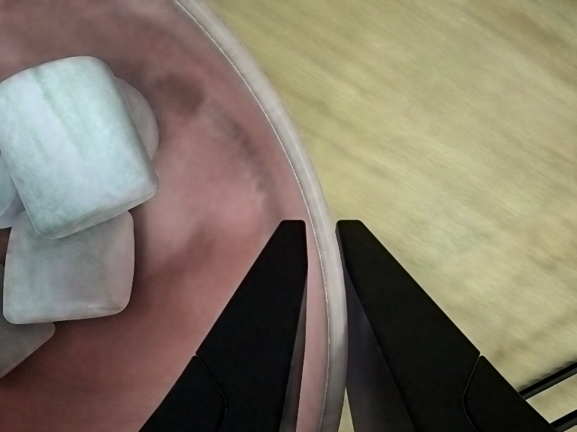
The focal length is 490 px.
1. Can you tell me which is farther away, the marshmallow at pixel 80,121 or the black wire basket at pixel 538,386?
black wire basket
2. What distance is point 475,198 from the camera at, in millimeters? Just the number.
201
3. Distance from point 470,82 to the black wire basket at pixel 538,386, in millimeters? Just the number.
130
4. If I drew a straight line from the marshmallow at pixel 80,121 to point 475,198, how long would it be, in millimeters? Just the number.
161
5. Depth of point 61,128 from the viewer, in millimeters? Just the number.
89
6. between point 2,173 and point 470,82 which is further from camera
point 470,82
7. Which of the two, point 150,190 or point 208,164, is further from the camera?
point 208,164
